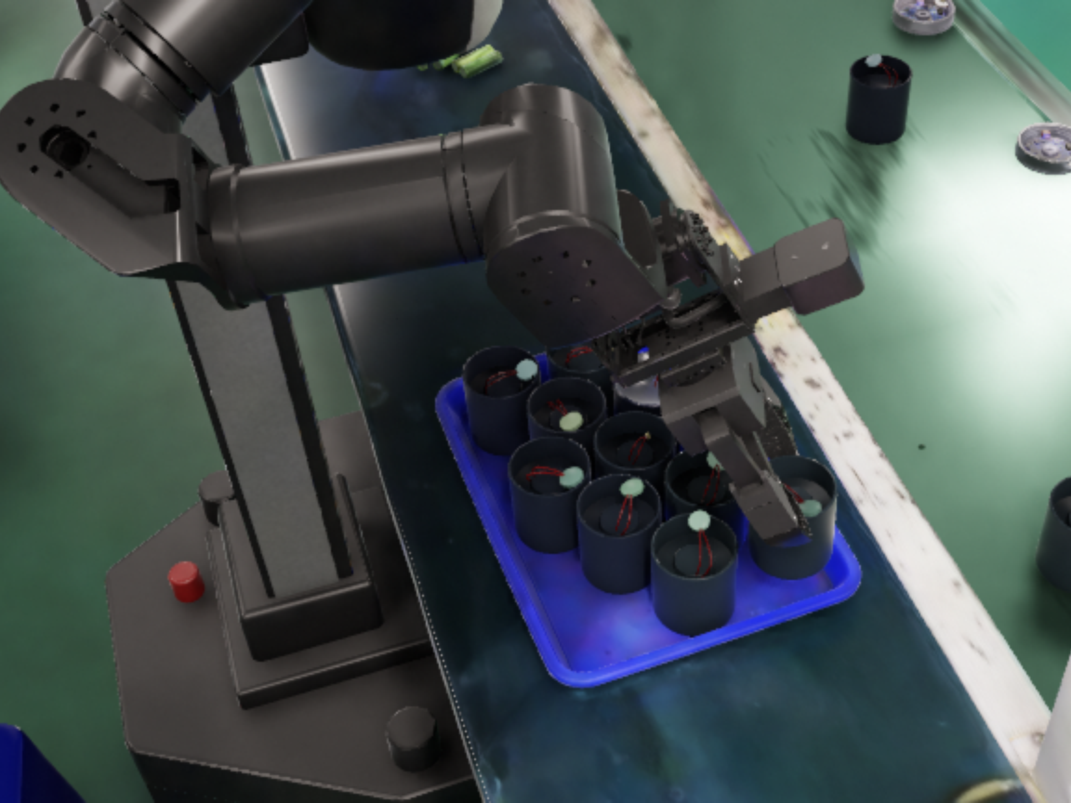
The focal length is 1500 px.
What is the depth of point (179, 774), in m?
1.61
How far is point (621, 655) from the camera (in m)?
1.09
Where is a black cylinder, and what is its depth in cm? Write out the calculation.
Location: (542, 491)
Opposite edges: (549, 437), (549, 553)
Apparent size = 553 − 437 = 116 px
Real size ≈ 9.0 cm
Depth = focal length × real size ÷ apparent size = 1500 × 9.0 ÷ 116 = 116.4 cm
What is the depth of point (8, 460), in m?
2.30
